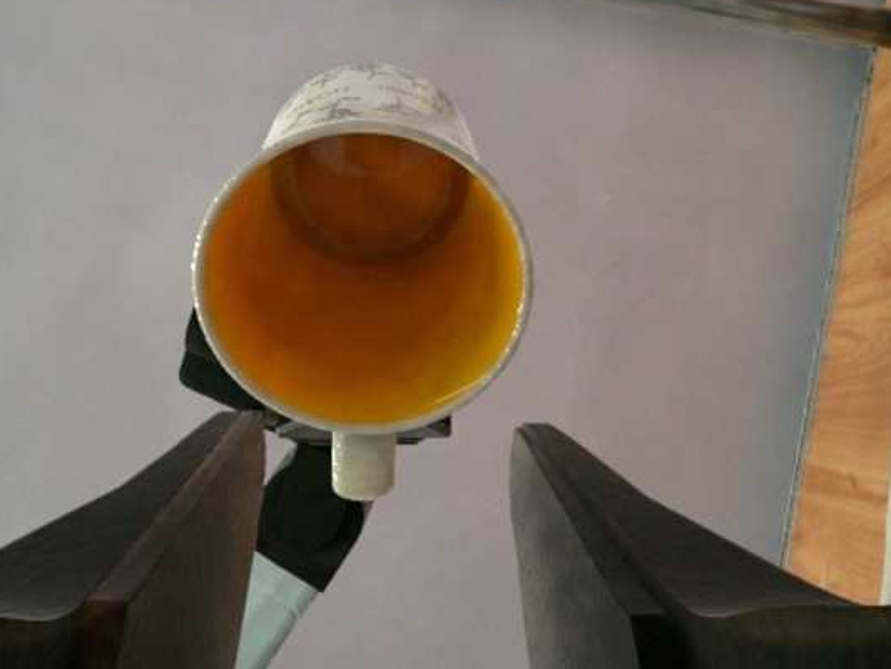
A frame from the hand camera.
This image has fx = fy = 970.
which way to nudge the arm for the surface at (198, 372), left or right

left

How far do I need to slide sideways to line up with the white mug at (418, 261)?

0.8 centimetres to the right

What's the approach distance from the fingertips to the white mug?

16.3 centimetres

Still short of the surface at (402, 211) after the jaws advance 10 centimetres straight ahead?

yes

